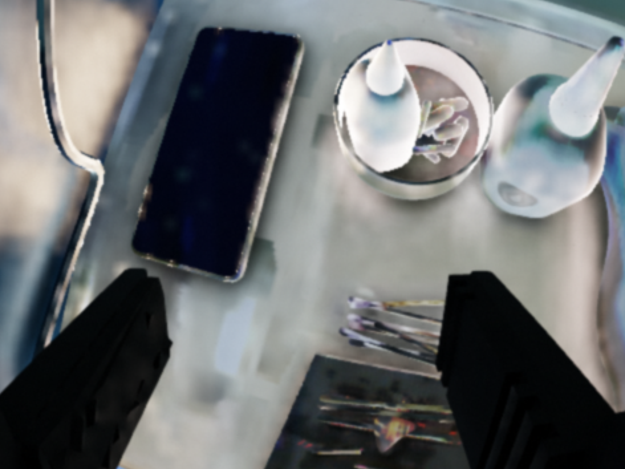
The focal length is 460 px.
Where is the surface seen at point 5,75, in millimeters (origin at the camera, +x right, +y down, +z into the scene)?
(-144, -75, 175)

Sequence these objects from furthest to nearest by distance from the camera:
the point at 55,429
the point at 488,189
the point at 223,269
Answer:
the point at 223,269 > the point at 488,189 > the point at 55,429

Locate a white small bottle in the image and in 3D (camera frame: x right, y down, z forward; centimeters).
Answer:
(390, 121), at (3.4, -4.9, 19.4)

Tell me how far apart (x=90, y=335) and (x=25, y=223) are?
213mm

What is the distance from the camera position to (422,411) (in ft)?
0.76

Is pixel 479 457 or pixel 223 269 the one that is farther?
pixel 223 269

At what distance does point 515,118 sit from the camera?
0.19 metres

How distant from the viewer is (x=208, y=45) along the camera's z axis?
27.7 centimetres

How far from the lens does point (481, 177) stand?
0.800 feet

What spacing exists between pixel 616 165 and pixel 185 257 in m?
0.25

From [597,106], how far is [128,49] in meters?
0.27

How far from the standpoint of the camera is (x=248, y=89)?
269 millimetres

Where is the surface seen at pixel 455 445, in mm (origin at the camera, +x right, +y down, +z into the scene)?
(79, 115, 226)

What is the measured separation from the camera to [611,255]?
0.707ft

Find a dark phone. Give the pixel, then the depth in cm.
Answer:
(205, 122), 27.0 cm

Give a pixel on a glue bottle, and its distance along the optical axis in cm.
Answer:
(568, 165), 18.2 cm

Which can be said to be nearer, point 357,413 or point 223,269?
point 357,413

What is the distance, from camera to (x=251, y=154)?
10.37 inches

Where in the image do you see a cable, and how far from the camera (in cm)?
(41, 24), 15.9 cm

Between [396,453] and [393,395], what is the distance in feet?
0.11

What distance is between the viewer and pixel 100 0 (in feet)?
0.73
